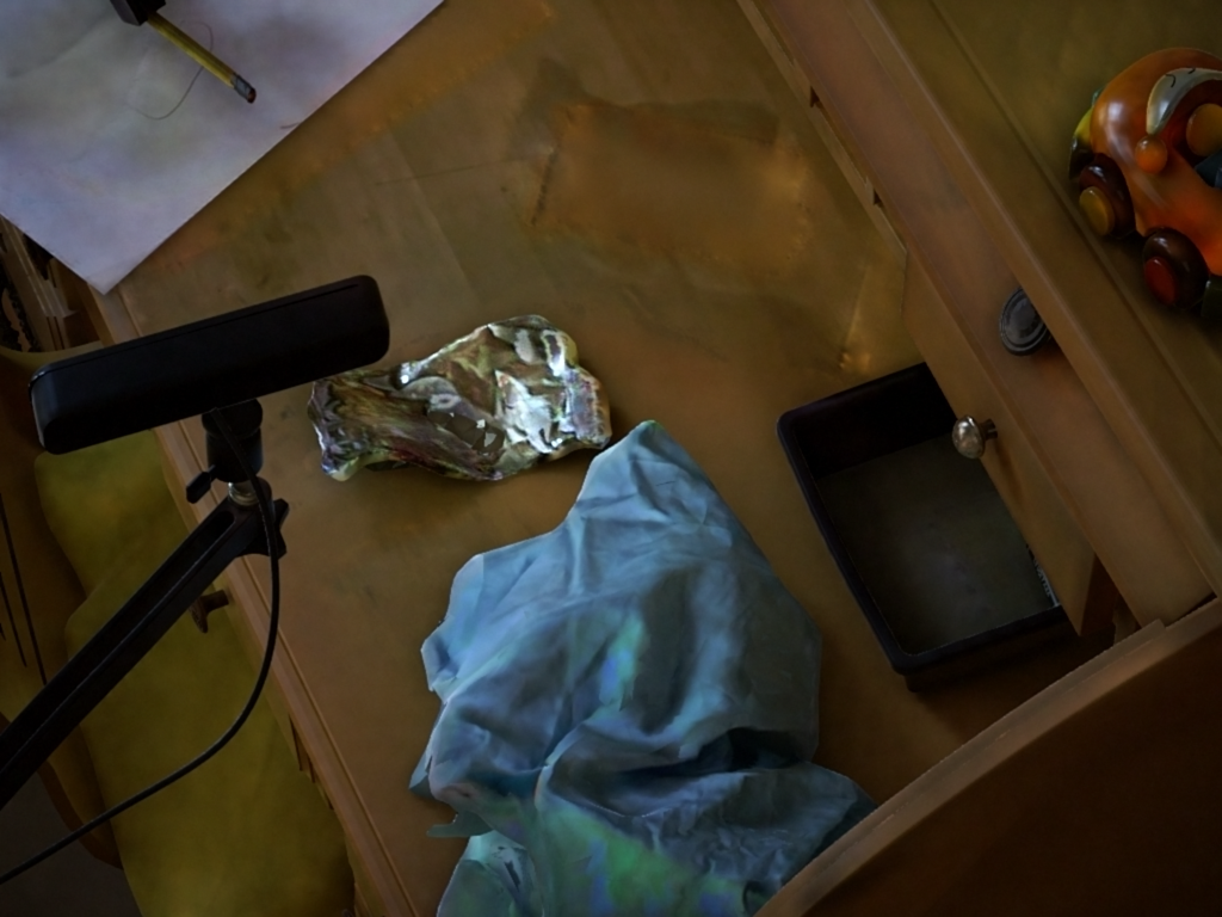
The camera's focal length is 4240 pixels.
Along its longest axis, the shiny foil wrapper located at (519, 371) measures 0.15 m.
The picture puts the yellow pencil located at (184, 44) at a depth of 2.42 m.
